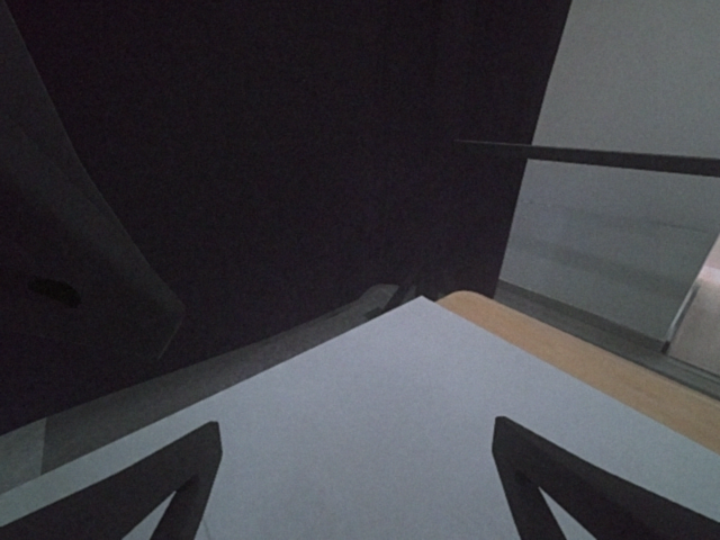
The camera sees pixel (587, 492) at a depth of 6 cm.
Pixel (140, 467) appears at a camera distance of 7 cm.
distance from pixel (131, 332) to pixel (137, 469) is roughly 4 cm
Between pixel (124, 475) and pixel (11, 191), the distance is 6 cm.
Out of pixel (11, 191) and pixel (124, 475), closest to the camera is pixel (11, 191).
